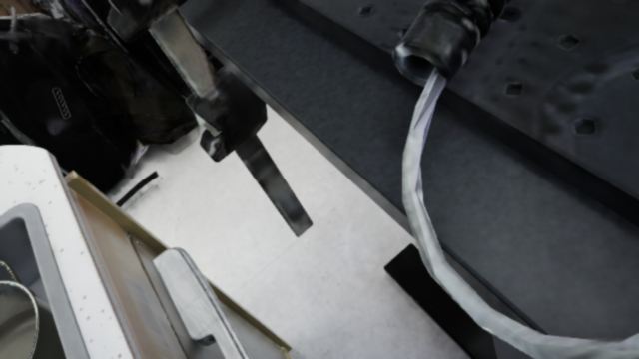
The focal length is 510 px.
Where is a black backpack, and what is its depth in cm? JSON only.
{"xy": [134, 96], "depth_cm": 120.6}
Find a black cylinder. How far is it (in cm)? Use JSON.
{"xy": [431, 46], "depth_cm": 13.8}
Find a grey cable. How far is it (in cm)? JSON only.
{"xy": [570, 347], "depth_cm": 9.2}
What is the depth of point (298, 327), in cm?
92.8
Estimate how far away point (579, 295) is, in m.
0.134
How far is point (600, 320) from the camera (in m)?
0.129
